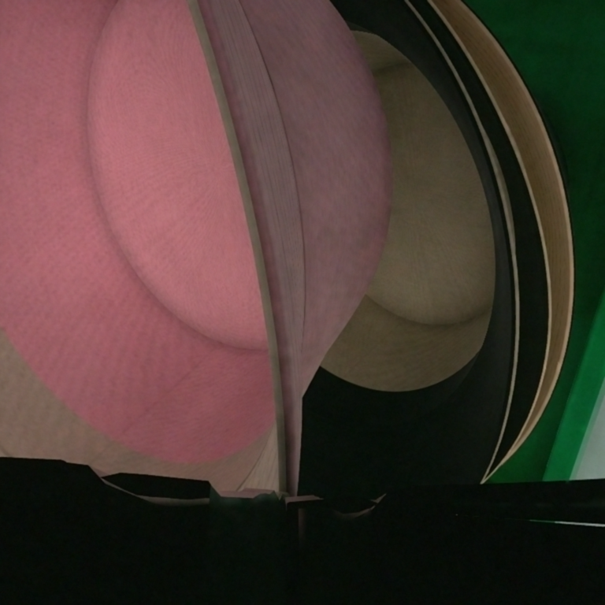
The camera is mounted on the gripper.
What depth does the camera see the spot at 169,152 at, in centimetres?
23.7 cm
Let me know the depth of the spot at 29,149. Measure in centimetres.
24.7 cm
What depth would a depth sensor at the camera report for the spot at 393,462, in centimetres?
26.9 cm
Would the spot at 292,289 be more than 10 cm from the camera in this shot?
nope
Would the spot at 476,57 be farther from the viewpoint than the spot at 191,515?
yep
